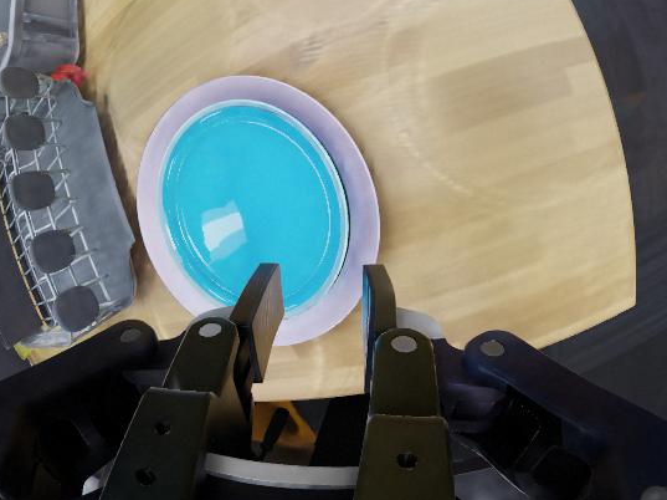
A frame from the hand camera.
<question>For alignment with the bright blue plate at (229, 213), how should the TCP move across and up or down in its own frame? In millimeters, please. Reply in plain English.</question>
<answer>It's 93 millimeters left and 13 millimeters down in the gripper's frame.</answer>
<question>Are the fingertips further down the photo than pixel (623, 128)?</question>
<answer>Yes.</answer>
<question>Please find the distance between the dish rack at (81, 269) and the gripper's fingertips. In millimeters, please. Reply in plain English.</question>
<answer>Distance is 417 millimeters.</answer>
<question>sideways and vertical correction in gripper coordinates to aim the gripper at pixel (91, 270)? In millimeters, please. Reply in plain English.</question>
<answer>The sideways and vertical offset from the gripper's axis to pixel (91, 270) is 329 millimeters left and 102 millimeters down.</answer>
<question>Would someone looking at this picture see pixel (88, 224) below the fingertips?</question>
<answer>No.</answer>
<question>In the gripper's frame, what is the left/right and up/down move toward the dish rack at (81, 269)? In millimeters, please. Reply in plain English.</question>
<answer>It's 356 millimeters left and 104 millimeters down.</answer>
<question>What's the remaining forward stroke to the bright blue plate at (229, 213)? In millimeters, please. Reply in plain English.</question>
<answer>151 millimeters more.</answer>
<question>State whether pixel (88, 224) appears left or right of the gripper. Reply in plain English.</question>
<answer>Looks like left.</answer>
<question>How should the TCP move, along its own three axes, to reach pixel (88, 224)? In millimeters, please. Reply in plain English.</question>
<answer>In the tool frame, the offset from the fingertips to pixel (88, 224) is 313 millimeters left, 38 millimeters down and 187 millimeters forward.</answer>
